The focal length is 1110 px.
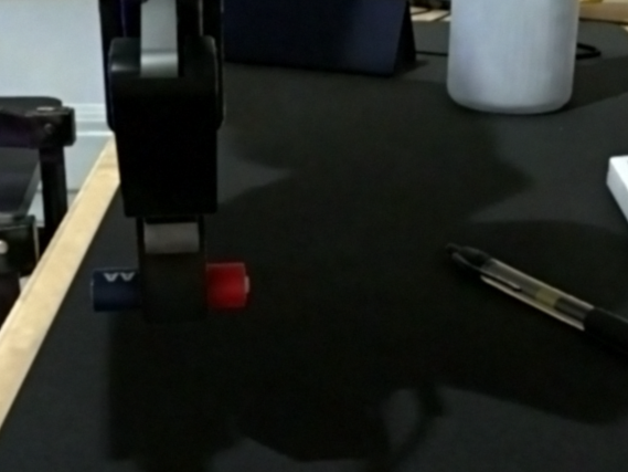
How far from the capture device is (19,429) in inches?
14.47

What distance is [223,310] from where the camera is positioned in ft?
1.49

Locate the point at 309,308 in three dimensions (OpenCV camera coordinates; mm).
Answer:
(-2, 30, 455)

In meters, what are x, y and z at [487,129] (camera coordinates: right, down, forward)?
(0.111, -0.068, 0.706)

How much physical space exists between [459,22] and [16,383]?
0.44 m

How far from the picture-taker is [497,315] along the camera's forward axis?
0.45 meters

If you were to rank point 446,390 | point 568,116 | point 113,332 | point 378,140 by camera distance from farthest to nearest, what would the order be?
1. point 568,116
2. point 378,140
3. point 113,332
4. point 446,390

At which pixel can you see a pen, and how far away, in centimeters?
(623,335), 41.7 centimeters

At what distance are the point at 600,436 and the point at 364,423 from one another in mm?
77

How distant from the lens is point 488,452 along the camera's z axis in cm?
35.7

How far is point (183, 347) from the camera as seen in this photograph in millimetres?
423

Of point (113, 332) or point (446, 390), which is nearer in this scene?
point (446, 390)

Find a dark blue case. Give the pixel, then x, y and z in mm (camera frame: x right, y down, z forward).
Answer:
[273, 17], at (-33, -174, 873)

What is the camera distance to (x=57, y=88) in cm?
137.0

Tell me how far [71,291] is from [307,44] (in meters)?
0.44

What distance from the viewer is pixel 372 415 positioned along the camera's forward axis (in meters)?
0.38

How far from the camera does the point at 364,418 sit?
37.6cm

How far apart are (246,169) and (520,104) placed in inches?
8.33
